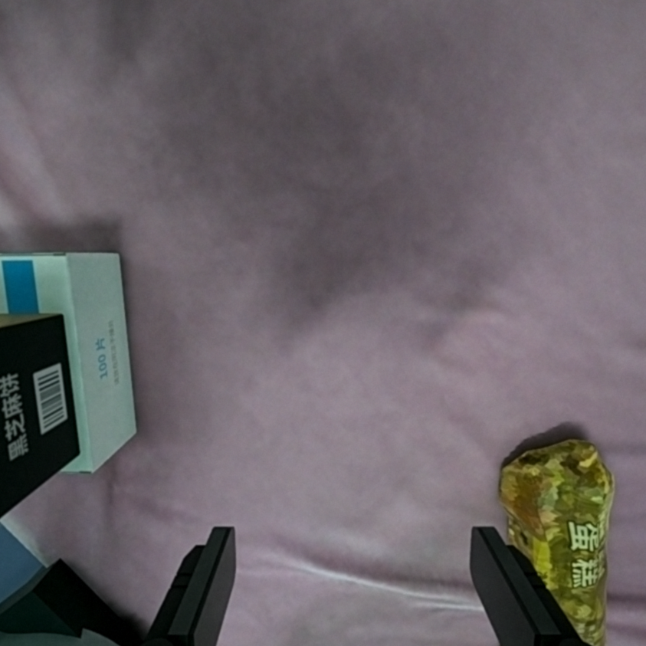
the spot at pixel column 421, row 464 depth value ... 26 centimetres
the white box at column 100, row 395 depth value ... 21 centimetres
the spot at pixel column 250, row 188 depth value ... 22 centimetres
the spot at pixel column 639, row 382 depth value ... 24 centimetres
the spot at pixel column 3, row 408 depth value ... 16 centimetres
the spot at pixel column 211, row 280 depth value ... 23 centimetres
spatial distance the spot at pixel column 211, row 280 to the white box at column 100, row 395 ... 10 centimetres
est. distance the spot at pixel column 130, row 298 to the spot at pixel column 639, row 382 ... 36 centimetres
